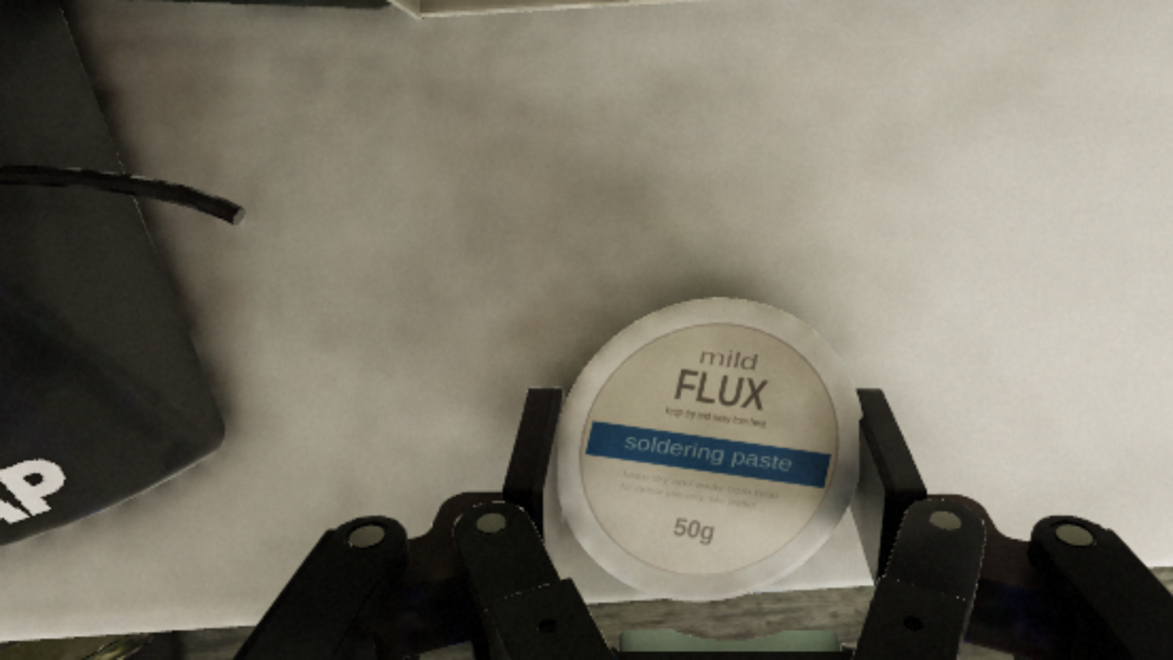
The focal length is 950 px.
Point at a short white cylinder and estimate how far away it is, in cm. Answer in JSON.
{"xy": [751, 457], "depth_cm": 17.8}
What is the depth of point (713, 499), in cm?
17.7
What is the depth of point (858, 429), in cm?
17.8
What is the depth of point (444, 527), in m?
0.156
